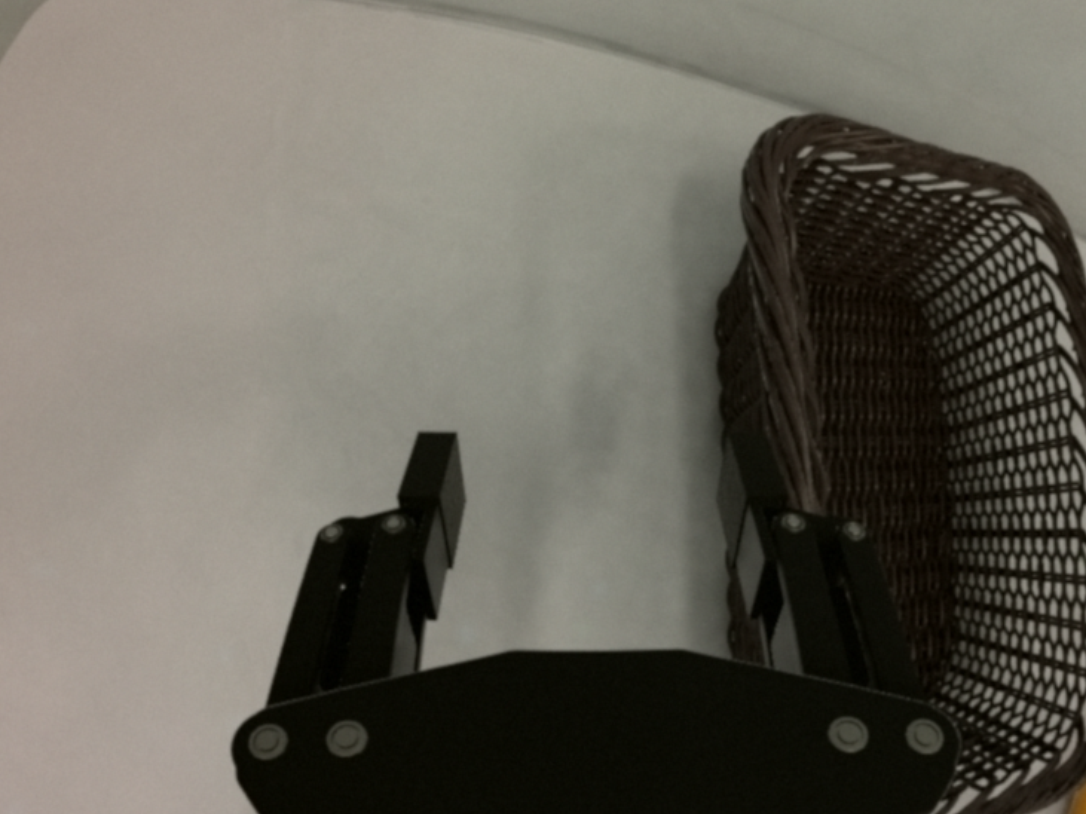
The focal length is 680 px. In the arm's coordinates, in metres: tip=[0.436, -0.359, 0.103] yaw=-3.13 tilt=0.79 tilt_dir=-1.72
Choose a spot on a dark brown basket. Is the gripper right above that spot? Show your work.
Dark brown basket: at (837, 351)
Where the gripper would land: (525, 511)
Error right in the image ~ 0.160 m
Error up in the image ~ 0.081 m
Image right, in the arm's axes = (cos(yaw), sin(yaw)) = (cos(-3.13), sin(-3.13)) = (-1.000, -0.012)
Image up, in the arm's axes = (-sin(yaw), cos(yaw)) = (0.012, -1.000)
Move = error right * image right + error up * image up = 0.160 * (-1.000, -0.012) + 0.081 * (0.012, -1.000) = (-0.159, -0.083) m
New position = tip + move = (0.436, -0.359) + (-0.159, -0.083) = (0.277, -0.442) m
Distance to move = sqrt((-0.159)**2 + (-0.083)**2) = 0.179 m
Lined up (within 0.02 m)? 0.179 >= 0.02, so no
